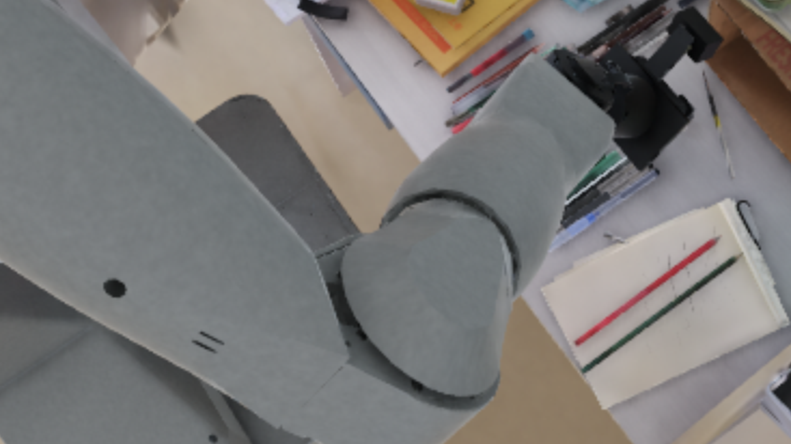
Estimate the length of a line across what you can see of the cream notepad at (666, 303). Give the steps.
Physical span ≈ 14.0 cm
Edges: (634, 235), (696, 368)
Span in the image = √((696 − 634)² + (368 − 235)²) = 147 px
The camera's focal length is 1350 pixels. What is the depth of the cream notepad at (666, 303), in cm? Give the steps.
Distance = focal length × physical span / span in the image = 1350 × 14.0 / 147 = 128.6 cm
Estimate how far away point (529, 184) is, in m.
0.860
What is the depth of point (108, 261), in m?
0.622
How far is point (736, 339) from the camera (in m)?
1.239
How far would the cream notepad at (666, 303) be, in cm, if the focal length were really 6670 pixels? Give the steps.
Distance = focal length × physical span / span in the image = 6670 × 14.0 / 147 = 635.2 cm
